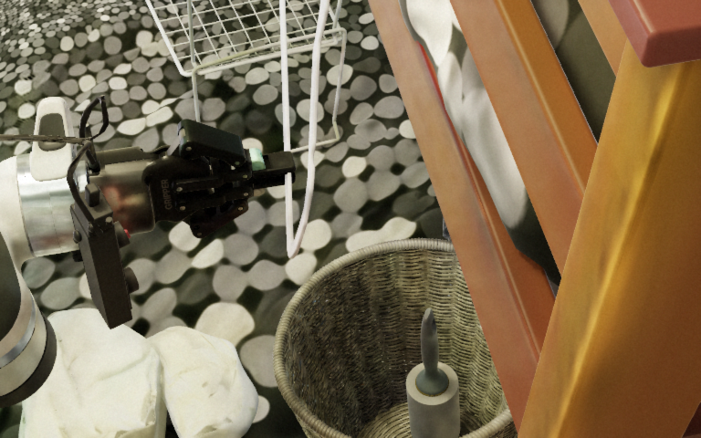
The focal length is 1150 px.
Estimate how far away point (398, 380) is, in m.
1.424
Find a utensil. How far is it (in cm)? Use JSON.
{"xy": [423, 402], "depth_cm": 132.5}
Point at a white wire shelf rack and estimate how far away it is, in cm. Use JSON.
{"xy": [238, 55], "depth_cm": 158.6}
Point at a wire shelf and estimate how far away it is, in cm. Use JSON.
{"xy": [263, 58], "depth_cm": 160.2}
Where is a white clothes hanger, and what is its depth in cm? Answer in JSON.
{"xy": [322, 14], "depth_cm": 97.2}
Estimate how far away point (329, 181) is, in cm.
169.5
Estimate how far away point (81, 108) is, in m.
1.741
